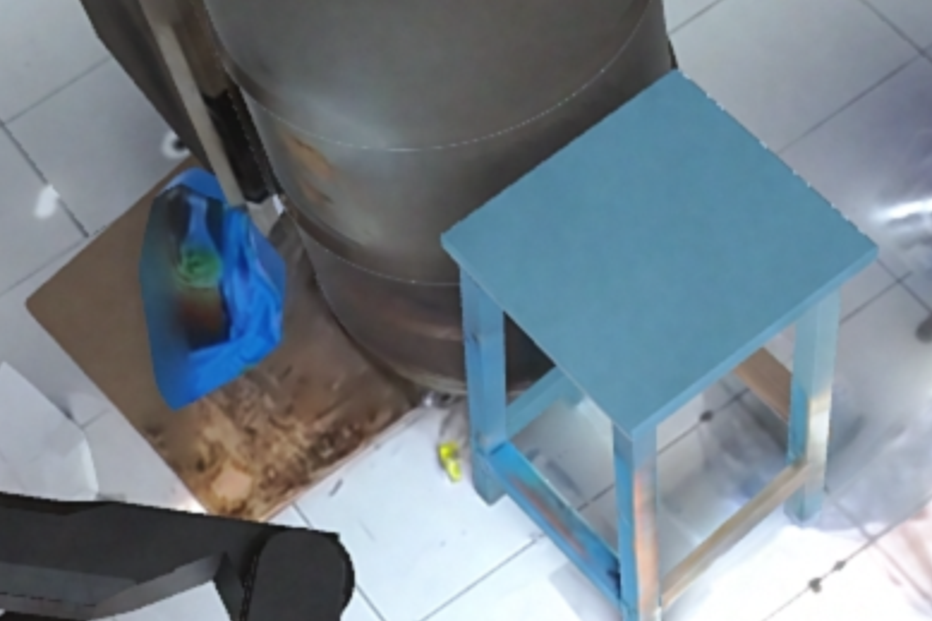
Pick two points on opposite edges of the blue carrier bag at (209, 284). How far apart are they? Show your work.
Actual size ≈ 22.6 cm
Edges: (141, 295), (284, 273)
Apparent size = √((284 − 141)² + (295 − 273)²) = 145 px
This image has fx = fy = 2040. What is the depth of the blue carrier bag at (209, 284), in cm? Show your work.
Depth = focal length × actual size ÷ apparent size = 2040 × 22.6 ÷ 145 = 318.0 cm
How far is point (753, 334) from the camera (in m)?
2.310
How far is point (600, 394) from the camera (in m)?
2.301
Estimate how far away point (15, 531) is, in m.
1.724
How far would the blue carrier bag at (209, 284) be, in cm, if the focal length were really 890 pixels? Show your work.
Depth = focal length × actual size ÷ apparent size = 890 × 22.6 ÷ 145 = 138.7 cm
